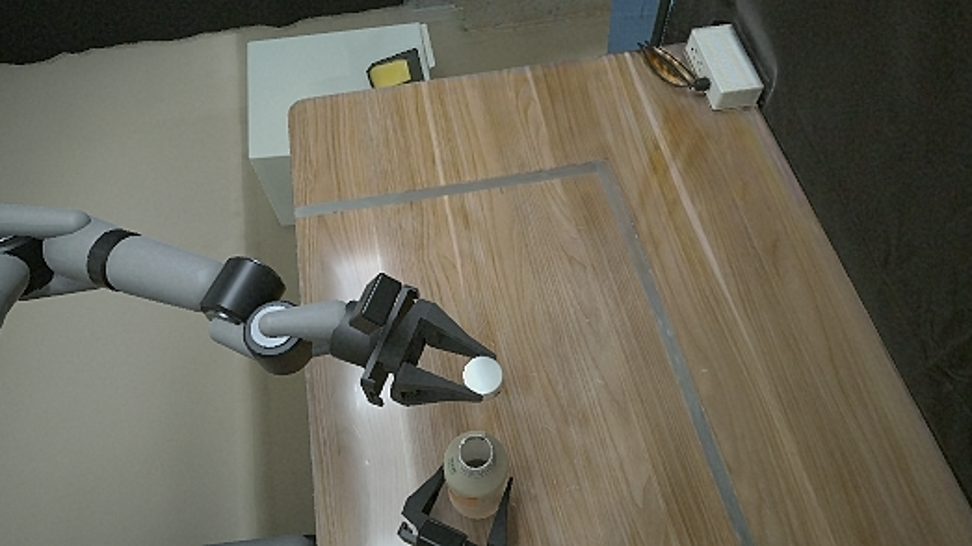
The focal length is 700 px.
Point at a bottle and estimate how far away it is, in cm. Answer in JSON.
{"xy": [478, 476], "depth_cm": 66.7}
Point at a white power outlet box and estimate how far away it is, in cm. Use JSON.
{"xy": [740, 80], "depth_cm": 108.4}
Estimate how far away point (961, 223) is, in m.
0.74
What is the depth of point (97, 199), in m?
2.07
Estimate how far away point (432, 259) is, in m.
0.97
